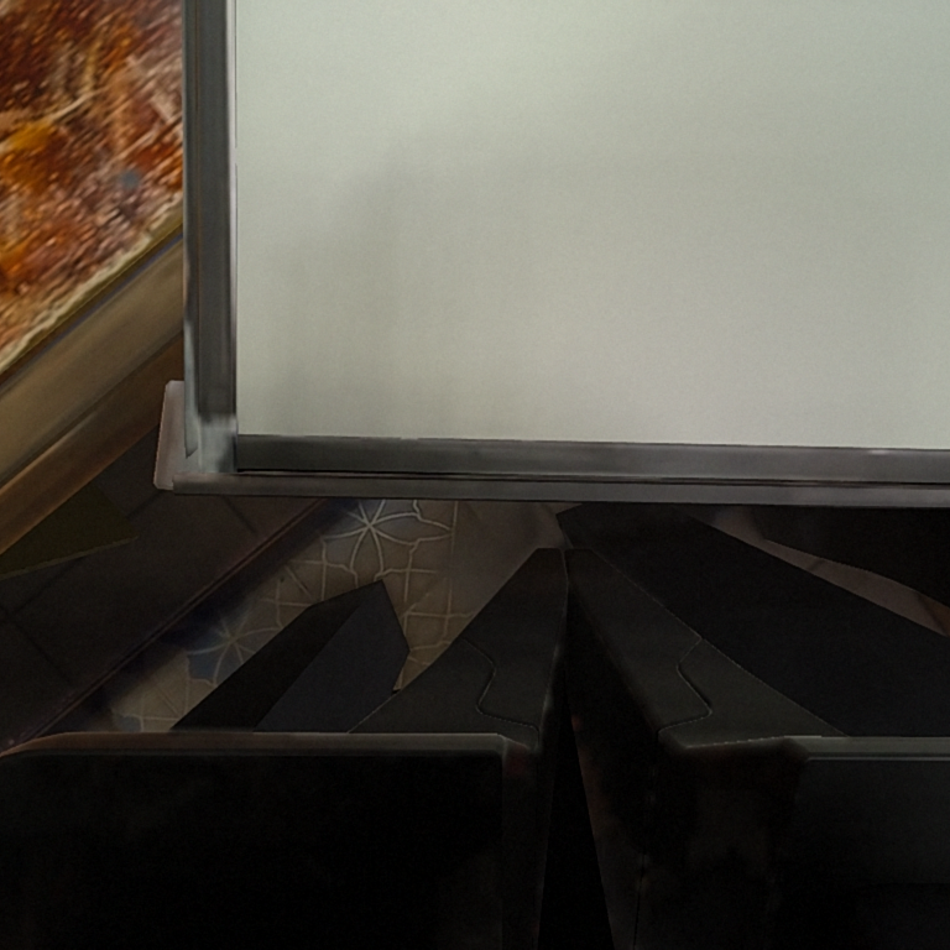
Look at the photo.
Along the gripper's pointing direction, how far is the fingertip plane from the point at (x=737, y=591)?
34.8 centimeters.
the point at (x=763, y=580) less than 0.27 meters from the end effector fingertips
No.
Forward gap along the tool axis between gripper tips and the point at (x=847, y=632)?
22.8 centimeters.
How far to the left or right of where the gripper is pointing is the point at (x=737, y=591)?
Right by 15.0 centimeters.
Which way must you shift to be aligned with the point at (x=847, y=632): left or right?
Right.
